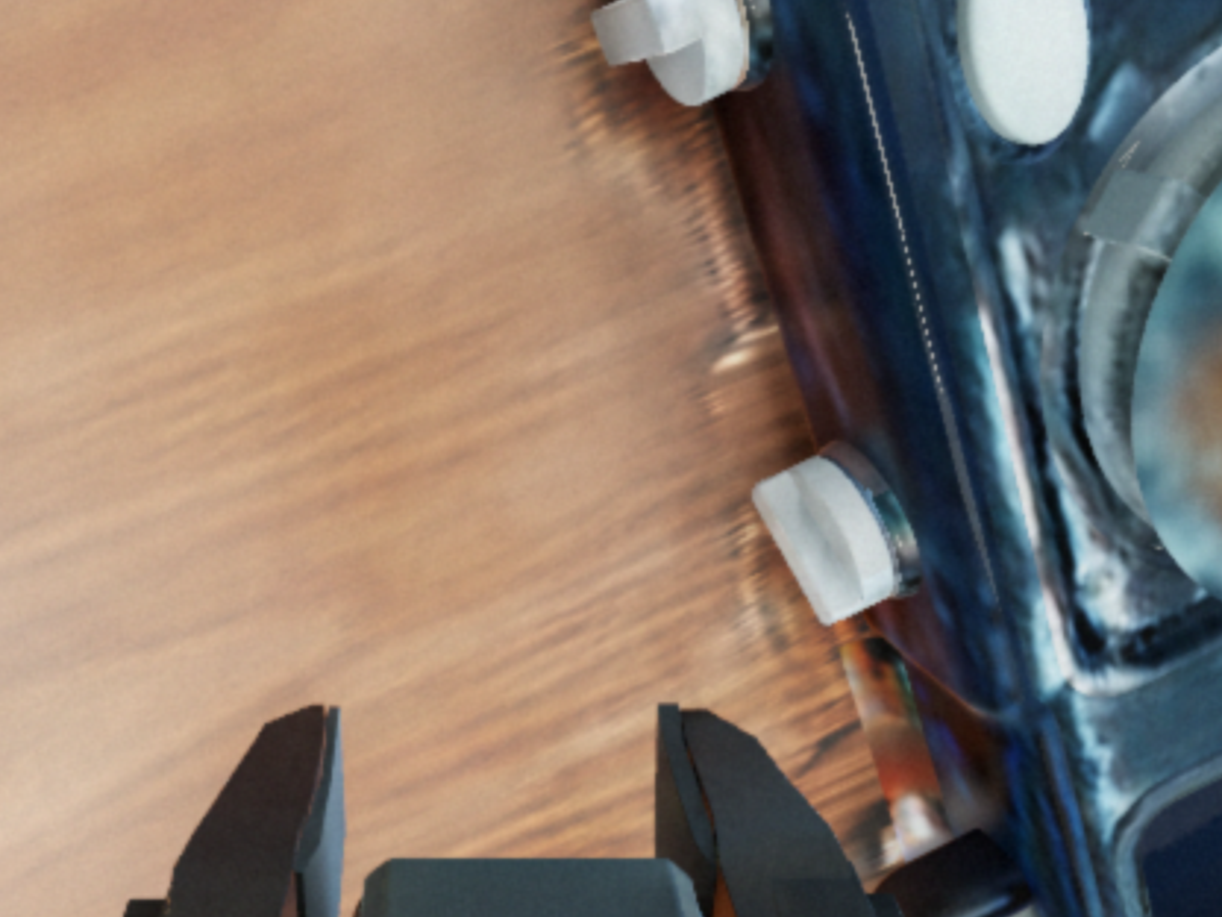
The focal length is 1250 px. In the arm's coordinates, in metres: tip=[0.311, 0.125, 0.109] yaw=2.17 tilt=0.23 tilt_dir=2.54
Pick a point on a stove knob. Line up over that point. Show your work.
Stove knob: at (835, 562)
Going straight down, the gripper lands at: (426, 617)
Offset right in the picture ≈ 0.067 m
Offset up in the picture ≈ 0.015 m
Picture right, in the arm's axes = (cos(yaw), sin(yaw)) = (cos(2.17), sin(2.17)) = (-0.564, 0.826)
Picture up, in the arm's axes = (-sin(yaw), cos(yaw)) = (-0.826, -0.564)
Move = offset right * picture right + offset up * picture up = 0.067 * (-0.564, 0.826) + 0.015 * (-0.826, -0.564) = (-0.050, 0.047) m
New position = tip + move = (0.311, 0.125) + (-0.050, 0.047) = (0.261, 0.172) m
Length of the move = sqrt((-0.050)^2 + 0.047^2) = 0.069 m
Lined up before moving (within 0.02 m)? 0.069 >= 0.02, so no
